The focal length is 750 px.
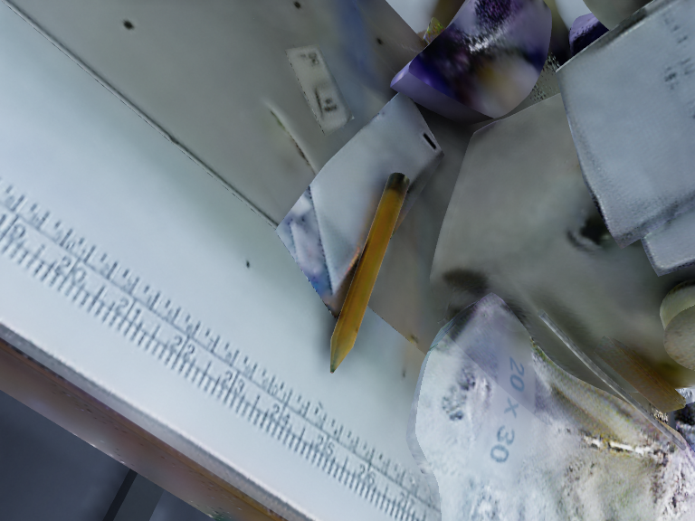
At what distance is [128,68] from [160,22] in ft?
0.105

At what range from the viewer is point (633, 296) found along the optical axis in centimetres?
34.6

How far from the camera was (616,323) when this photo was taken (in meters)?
0.363

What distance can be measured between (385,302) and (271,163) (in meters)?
0.088

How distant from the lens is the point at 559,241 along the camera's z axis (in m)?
0.341

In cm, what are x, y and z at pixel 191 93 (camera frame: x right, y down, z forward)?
(-6.8, -7.3, 32.8)

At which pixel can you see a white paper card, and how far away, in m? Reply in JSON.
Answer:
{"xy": [399, 133], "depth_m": 0.412}

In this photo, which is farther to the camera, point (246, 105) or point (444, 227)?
point (444, 227)

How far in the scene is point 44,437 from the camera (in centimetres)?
96.9

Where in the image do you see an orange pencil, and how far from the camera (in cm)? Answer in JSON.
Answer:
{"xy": [350, 332], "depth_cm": 33.3}

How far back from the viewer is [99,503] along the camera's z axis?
991mm

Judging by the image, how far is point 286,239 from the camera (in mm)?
338

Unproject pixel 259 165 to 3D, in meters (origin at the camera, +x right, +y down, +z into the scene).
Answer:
(-0.040, -0.043, 0.342)

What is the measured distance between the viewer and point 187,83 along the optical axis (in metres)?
0.329

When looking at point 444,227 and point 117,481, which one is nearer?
point 444,227

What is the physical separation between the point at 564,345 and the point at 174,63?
0.235 metres

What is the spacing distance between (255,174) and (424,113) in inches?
5.43

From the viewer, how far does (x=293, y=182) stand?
1.157 feet

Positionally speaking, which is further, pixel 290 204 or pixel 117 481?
pixel 117 481
